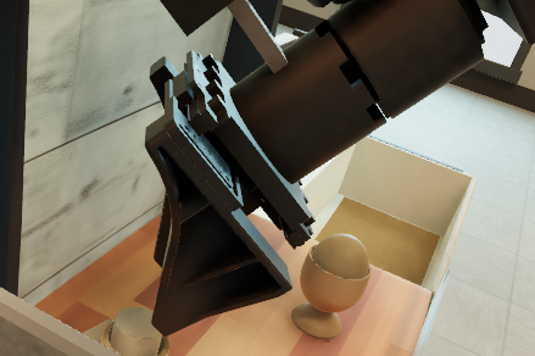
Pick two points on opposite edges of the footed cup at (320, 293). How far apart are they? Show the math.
Real size ≈ 4.1 cm
Edge pixels: (299, 284), (351, 306)
Apparent size = sqrt((351 - 299)^2 + (306 - 284)^2) = 56 px
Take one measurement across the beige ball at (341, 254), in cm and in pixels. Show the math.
Real size ≈ 3.9 cm
Edge pixels: (319, 243), (368, 268)
Apparent size = sqrt((368 - 319)^2 + (268 - 243)^2) = 55 px
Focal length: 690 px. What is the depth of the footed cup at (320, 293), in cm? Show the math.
Depth = focal length * real size / apparent size = 690 * 4.1 / 56 = 50.5 cm
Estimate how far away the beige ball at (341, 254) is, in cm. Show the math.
Depth = focal length * real size / apparent size = 690 * 3.9 / 55 = 48.9 cm
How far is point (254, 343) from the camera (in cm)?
50.3
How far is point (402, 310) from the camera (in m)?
0.587
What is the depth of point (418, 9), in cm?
29.4
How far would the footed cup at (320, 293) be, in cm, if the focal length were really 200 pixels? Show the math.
Depth = focal length * real size / apparent size = 200 * 4.1 / 56 = 14.6 cm
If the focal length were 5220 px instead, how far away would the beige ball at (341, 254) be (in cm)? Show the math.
Depth = focal length * real size / apparent size = 5220 * 3.9 / 55 = 370.1 cm
